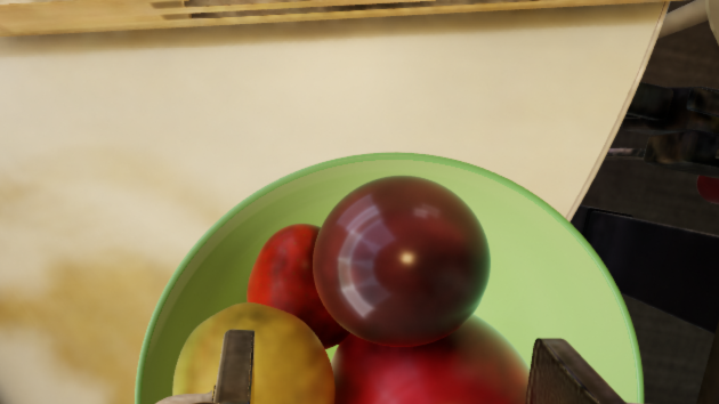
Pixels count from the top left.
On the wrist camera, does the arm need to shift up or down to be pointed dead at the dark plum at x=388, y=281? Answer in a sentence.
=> Pointing the TCP at the dark plum at x=388, y=281 means moving it in the image up.
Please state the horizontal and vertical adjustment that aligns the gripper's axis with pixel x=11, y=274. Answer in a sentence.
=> To line the gripper up with pixel x=11, y=274 in its own frame, it should move 134 millimetres to the left and 17 millimetres down.
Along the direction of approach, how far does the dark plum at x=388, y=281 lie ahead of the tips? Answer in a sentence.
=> The approach-axis offset between the TCP and the dark plum at x=388, y=281 is 30 millimetres.
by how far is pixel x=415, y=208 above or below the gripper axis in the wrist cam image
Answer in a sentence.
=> In the eye-in-hand camera, the up/down gap between the gripper's aim and pixel x=415, y=208 is 29 millimetres up.
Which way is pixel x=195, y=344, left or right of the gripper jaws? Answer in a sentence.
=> Pixel x=195, y=344 lies to the gripper's left.
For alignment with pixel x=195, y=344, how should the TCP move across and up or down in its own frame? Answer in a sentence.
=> To center pixel x=195, y=344 on the tool axis, the gripper moves 52 millimetres to the left and 15 millimetres down.
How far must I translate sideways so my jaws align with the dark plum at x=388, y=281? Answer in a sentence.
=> Laterally, the dark plum at x=388, y=281 lies away from the gripper tips by 5 millimetres to the right.
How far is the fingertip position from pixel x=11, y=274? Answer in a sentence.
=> The separation between the fingertips and pixel x=11, y=274 measures 180 millimetres.
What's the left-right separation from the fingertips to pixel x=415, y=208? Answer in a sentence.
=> The horizontal offset in the image from the tool tip to pixel x=415, y=208 is 13 millimetres to the right.
